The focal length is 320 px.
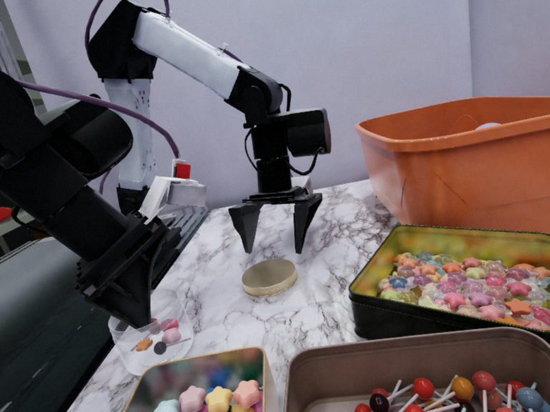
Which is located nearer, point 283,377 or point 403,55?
point 283,377

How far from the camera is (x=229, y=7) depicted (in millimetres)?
805

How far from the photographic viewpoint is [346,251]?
1.723ft

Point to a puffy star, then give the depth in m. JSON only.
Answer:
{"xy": [249, 388], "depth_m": 0.275}

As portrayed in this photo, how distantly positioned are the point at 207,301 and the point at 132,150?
31.0 centimetres

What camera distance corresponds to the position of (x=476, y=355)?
0.830 ft

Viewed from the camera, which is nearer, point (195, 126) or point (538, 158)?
point (538, 158)

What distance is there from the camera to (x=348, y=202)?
0.74 m

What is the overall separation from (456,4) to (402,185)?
1.950 feet

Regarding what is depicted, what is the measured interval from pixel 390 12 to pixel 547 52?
0.36 metres

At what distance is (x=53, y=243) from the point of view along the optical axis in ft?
3.12

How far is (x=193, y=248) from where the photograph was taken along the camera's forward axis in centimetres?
68.3

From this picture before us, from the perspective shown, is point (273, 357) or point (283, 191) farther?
point (283, 191)

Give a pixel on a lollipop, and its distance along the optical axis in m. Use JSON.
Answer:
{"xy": [485, 383], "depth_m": 0.236}

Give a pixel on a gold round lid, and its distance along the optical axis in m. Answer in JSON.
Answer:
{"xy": [276, 279], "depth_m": 0.462}

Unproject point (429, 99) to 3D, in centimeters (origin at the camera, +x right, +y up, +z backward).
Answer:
(39.9, 27.7, -83.7)

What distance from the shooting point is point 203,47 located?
0.49 metres

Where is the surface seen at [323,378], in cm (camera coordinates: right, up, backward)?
(4.1, -14.6, -27.4)

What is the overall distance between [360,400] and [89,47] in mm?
607

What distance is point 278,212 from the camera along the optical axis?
2.569 feet
